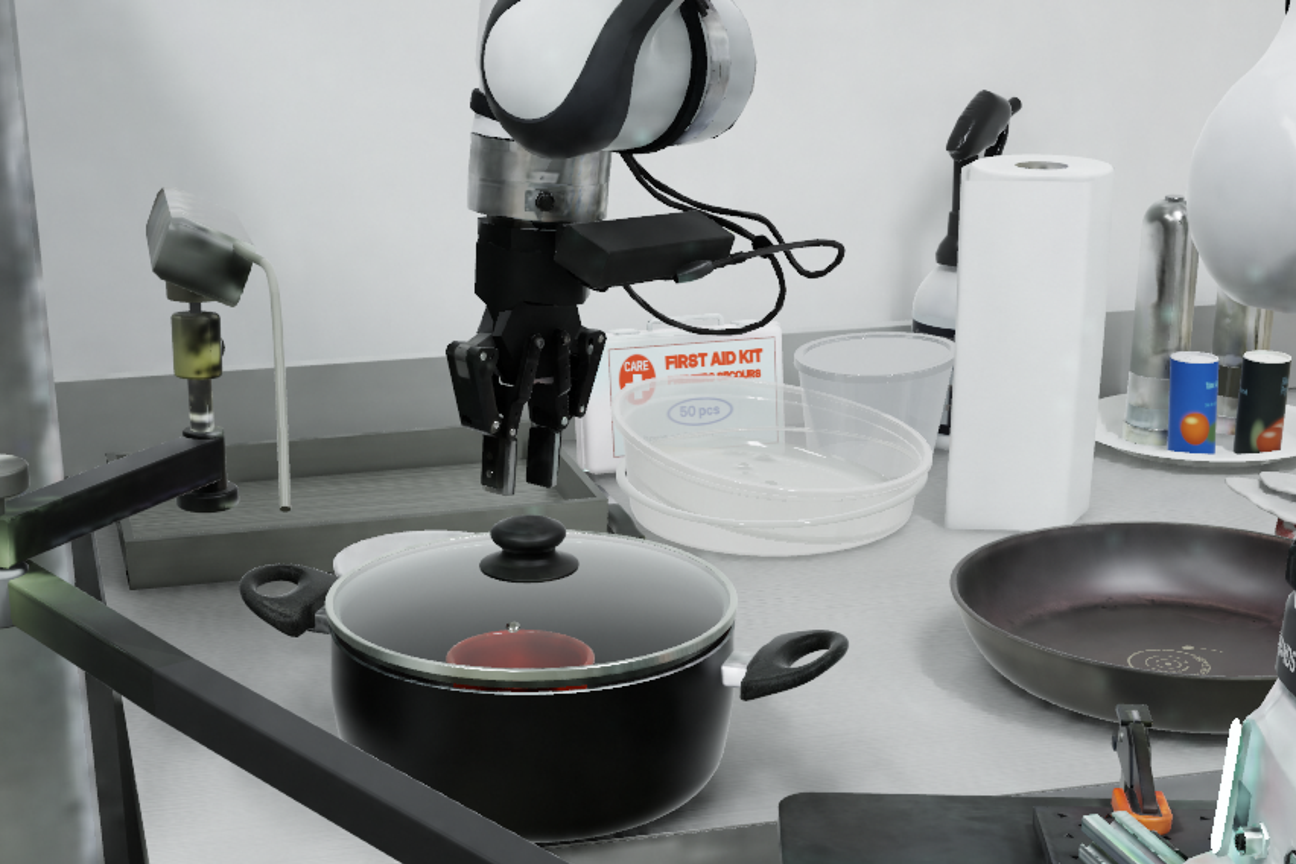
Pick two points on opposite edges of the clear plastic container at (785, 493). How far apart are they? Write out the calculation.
Real size ≈ 24.4 cm
Edge pixels: (625, 455), (926, 483)
Size in pixels = sqrt((926 - 625)^2 + (483 - 455)^2) = 302 px
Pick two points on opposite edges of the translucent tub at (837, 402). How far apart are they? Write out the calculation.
Real size ≈ 11.3 cm
Edge pixels: (810, 417), (941, 413)
Size in pixels = sqrt((941 - 810)^2 + (417 - 413)^2) = 131 px
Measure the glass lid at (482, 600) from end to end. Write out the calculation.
Real size ≈ 24.5 cm
Edge pixels: (325, 600), (737, 600)
Size in pixels = 737 - 325 = 412 px
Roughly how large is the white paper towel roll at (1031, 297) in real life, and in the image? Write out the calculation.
Real size ≈ 30.1 cm
Edge pixels: (1021, 530), (1038, 155)
Size in pixels = sqrt((1038 - 1021)^2 + (530 - 155)^2) = 375 px
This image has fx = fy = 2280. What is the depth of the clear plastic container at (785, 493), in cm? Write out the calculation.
Depth = focal length * real size / size in pixels = 2280 * 24.4 / 302 = 184.2 cm
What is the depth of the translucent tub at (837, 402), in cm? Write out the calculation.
Depth = focal length * real size / size in pixels = 2280 * 11.3 / 131 = 196.7 cm
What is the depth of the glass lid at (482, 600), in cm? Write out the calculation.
Depth = focal length * real size / size in pixels = 2280 * 24.5 / 412 = 135.6 cm
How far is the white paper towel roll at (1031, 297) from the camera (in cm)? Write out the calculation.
Depth = focal length * real size / size in pixels = 2280 * 30.1 / 375 = 183.0 cm
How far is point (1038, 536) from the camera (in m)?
1.666
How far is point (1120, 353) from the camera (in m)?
2.177
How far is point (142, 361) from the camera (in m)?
1.998
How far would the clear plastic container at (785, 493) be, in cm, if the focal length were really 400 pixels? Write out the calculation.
Depth = focal length * real size / size in pixels = 400 * 24.4 / 302 = 32.3 cm
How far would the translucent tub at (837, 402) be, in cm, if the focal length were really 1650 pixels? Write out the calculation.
Depth = focal length * real size / size in pixels = 1650 * 11.3 / 131 = 142.3 cm
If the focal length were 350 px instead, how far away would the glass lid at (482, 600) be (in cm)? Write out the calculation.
Depth = focal length * real size / size in pixels = 350 * 24.5 / 412 = 20.8 cm
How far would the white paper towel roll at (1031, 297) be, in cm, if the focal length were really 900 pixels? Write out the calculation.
Depth = focal length * real size / size in pixels = 900 * 30.1 / 375 = 72.2 cm
